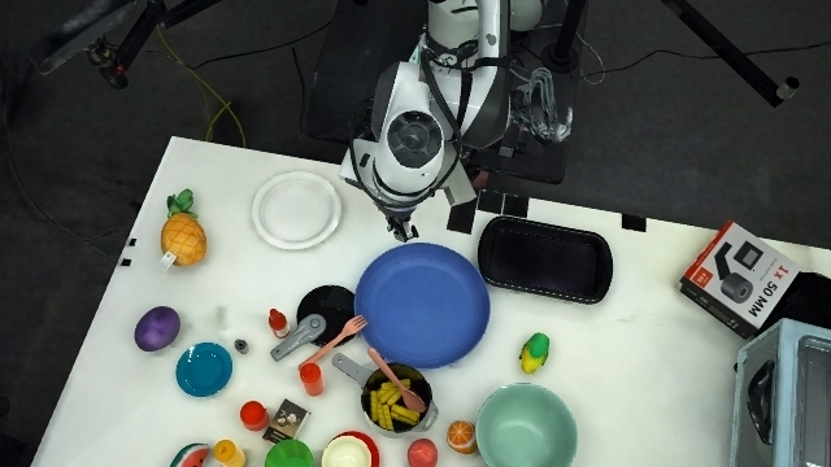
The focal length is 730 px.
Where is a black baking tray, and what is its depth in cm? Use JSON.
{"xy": [549, 254], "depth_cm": 143.0}
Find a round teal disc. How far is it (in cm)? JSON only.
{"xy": [216, 366], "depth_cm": 130.5}
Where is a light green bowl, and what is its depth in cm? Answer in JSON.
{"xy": [530, 440], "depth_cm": 125.7}
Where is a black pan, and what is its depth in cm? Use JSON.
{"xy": [321, 319], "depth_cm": 133.2}
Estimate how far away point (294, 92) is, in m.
2.544
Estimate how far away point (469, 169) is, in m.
1.607
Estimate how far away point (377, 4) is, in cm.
176.5
